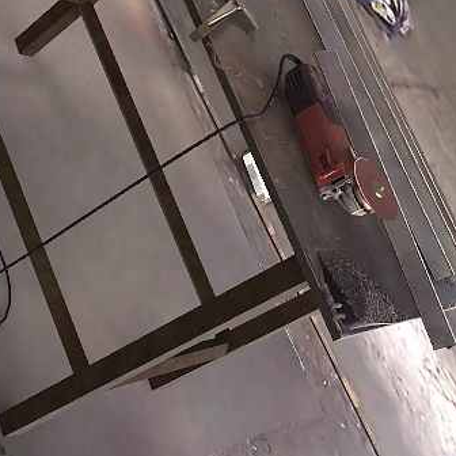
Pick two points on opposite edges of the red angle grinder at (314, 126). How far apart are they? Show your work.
Real span ≈ 25.4 cm
Opposite edges: (285, 78), (368, 213)
Apparent span = √((368 − 285)² + (213 − 78)²) = 158 px
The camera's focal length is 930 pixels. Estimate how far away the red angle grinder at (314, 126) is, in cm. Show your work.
Distance = focal length × real span ÷ apparent span = 930 × 25.4 ÷ 158 = 149.5 cm
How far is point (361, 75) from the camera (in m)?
1.741
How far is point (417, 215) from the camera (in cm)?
163.5
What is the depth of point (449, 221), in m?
1.722
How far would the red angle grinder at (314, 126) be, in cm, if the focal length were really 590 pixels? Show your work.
Distance = focal length × real span ÷ apparent span = 590 × 25.4 ÷ 158 = 94.8 cm
